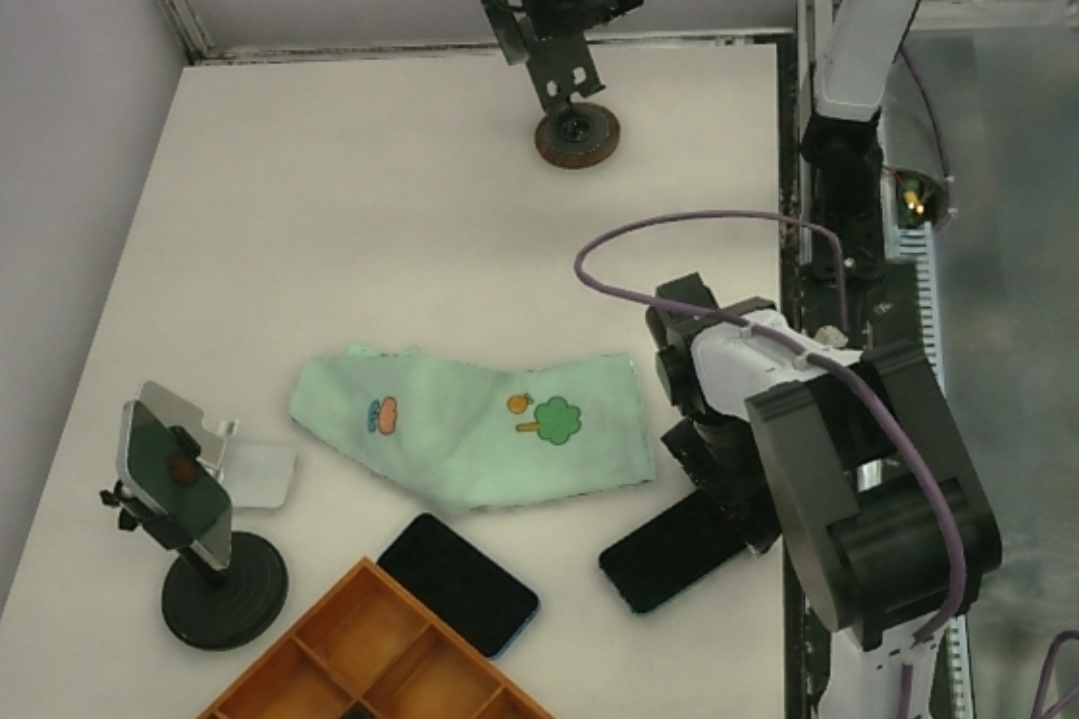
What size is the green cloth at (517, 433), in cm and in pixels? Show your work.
Real span ≈ 33.2 cm
Opposite edges: (300, 425), (648, 438)
Span in pixels = √((648 − 300)² + (438 − 425)²) = 348 px
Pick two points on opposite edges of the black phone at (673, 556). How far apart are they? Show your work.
Real span ≈ 7.2 cm
Opposite edges: (649, 520), (693, 586)
Span in pixels = √((693 − 649)² + (586 − 520)²) = 79 px
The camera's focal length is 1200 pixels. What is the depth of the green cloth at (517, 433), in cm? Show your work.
Distance = focal length × real span / span in pixels = 1200 × 33.2 / 348 = 114.5 cm
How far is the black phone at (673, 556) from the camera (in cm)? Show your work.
Distance = focal length × real span / span in pixels = 1200 × 7.2 / 79 = 109.4 cm
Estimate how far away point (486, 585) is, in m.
1.036
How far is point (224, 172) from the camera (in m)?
1.332
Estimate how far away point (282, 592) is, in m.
1.055
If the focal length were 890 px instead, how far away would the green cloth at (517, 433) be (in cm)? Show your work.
Distance = focal length × real span / span in pixels = 890 × 33.2 / 348 = 84.9 cm
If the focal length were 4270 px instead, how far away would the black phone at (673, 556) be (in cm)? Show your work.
Distance = focal length × real span / span in pixels = 4270 × 7.2 / 79 = 389.2 cm
